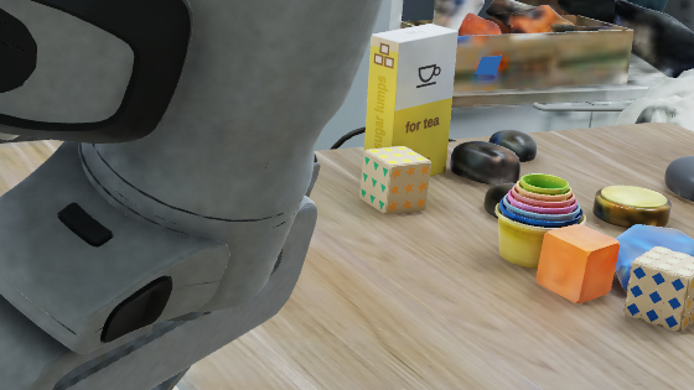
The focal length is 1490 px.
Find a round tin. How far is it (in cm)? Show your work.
Pixel: (612, 212)
Edge pixels: (595, 200), (670, 215)
Apparent size = sqrt((670 - 595)**2 + (215 - 200)**2) = 76 px
Real size ~ 8.1 cm
Distance from the camera = focal length * real size / apparent size = 1490 * 8.1 / 76 = 158.8 cm
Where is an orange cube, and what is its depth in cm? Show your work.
Pixel: (573, 263)
Edge pixels: (540, 255), (614, 271)
Apparent size = sqrt((614 - 540)**2 + (271 - 255)**2) = 76 px
Real size ~ 7.1 cm
Distance from the camera = focal length * real size / apparent size = 1490 * 7.1 / 76 = 139.2 cm
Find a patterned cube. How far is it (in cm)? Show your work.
Pixel: (387, 181)
Edge pixels: (362, 176), (428, 183)
Apparent size = sqrt((428 - 362)**2 + (183 - 176)**2) = 66 px
Real size ~ 7.3 cm
Distance from the camera = focal length * real size / apparent size = 1490 * 7.3 / 66 = 164.8 cm
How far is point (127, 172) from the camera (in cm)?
53.1
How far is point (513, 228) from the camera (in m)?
1.463
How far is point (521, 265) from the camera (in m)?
1.477
